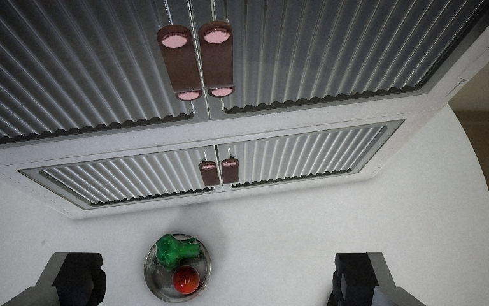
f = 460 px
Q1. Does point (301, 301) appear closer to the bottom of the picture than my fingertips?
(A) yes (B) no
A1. (A) yes

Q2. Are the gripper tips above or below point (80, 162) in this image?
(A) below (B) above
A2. (A) below

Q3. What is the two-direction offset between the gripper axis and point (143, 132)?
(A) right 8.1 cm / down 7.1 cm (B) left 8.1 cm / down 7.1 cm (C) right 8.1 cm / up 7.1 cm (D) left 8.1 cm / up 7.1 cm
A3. (B) left 8.1 cm / down 7.1 cm

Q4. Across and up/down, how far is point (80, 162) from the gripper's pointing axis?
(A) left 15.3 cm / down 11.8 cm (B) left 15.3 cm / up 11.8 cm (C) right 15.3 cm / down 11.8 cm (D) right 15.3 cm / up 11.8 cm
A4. (A) left 15.3 cm / down 11.8 cm

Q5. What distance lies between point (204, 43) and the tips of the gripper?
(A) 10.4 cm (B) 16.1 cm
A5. (B) 16.1 cm

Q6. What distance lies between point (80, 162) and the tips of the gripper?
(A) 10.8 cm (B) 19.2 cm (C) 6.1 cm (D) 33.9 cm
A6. (D) 33.9 cm

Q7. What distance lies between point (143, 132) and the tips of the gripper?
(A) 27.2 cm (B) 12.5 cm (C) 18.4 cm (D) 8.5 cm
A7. (A) 27.2 cm

